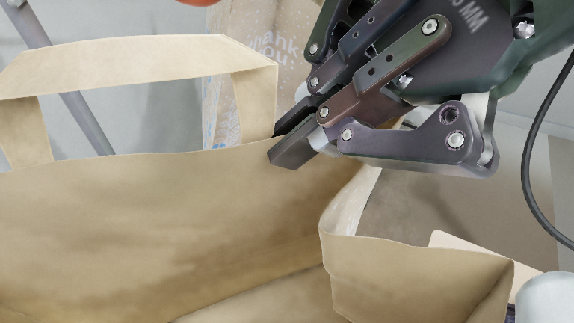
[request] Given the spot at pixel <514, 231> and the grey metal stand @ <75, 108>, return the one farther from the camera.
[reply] spot at pixel <514, 231>
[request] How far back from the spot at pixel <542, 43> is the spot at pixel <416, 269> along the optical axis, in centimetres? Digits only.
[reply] 6.1
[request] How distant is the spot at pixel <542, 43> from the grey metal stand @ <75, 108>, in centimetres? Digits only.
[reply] 60.2
